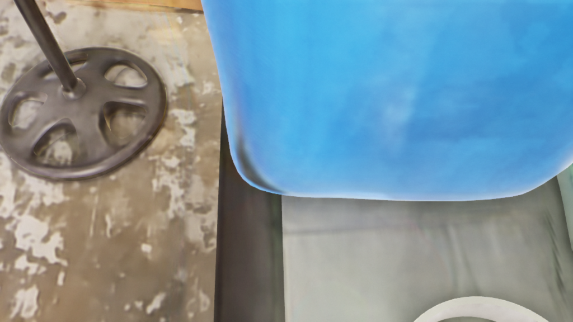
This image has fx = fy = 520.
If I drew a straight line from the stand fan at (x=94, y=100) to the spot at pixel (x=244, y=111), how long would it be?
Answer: 1.17 meters
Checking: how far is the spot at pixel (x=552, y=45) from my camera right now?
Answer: 0.15 meters
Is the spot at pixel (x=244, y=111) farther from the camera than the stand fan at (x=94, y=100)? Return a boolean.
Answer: False
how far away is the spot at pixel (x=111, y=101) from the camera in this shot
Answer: 1.29 meters
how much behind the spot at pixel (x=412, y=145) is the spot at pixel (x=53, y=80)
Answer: 1.13 meters
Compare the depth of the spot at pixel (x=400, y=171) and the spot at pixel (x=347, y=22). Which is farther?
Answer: The spot at pixel (x=400, y=171)
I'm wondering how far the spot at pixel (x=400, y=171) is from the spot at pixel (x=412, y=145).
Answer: 0.02 meters
